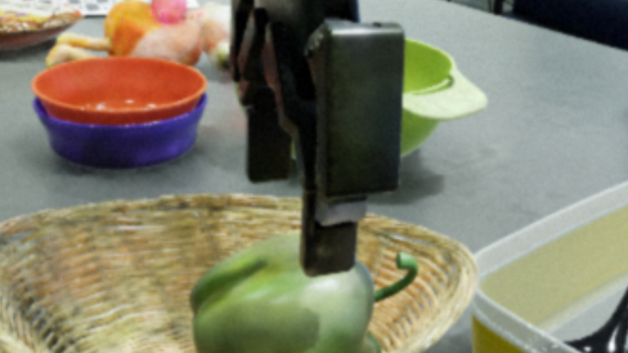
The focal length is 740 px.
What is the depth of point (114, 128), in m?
0.56
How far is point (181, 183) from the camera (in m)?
0.58
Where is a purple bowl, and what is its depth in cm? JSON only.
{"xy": [95, 152], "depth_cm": 57.7}
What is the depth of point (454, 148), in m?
0.69
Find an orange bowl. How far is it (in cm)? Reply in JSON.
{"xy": [164, 86], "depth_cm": 67.7}
